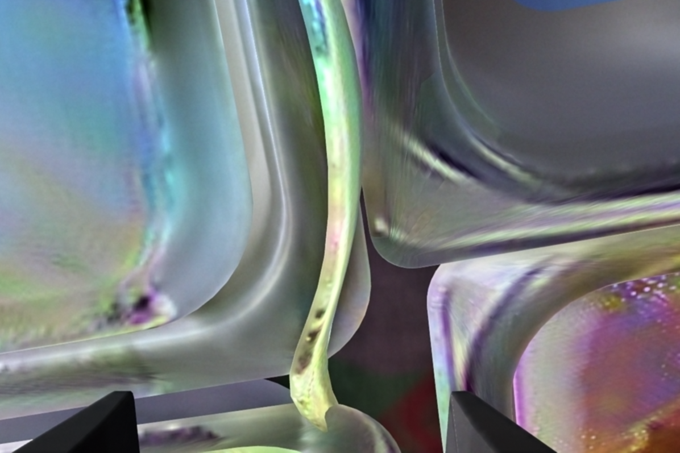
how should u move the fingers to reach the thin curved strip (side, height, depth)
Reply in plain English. The arm brings its fingertips to the thin curved strip by translating the gripper 0.008 metres to the right, 0.022 metres up and 0.055 metres forward.
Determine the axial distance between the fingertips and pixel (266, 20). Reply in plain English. Counting only the direction the gripper points, pixel (266, 20) is ahead of the jaw tips by 0.068 metres.
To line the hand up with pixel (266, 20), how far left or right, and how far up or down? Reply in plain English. For a straight-on approach to pixel (266, 20), shift the end effector 0.006 metres to the left and 0.045 metres up.
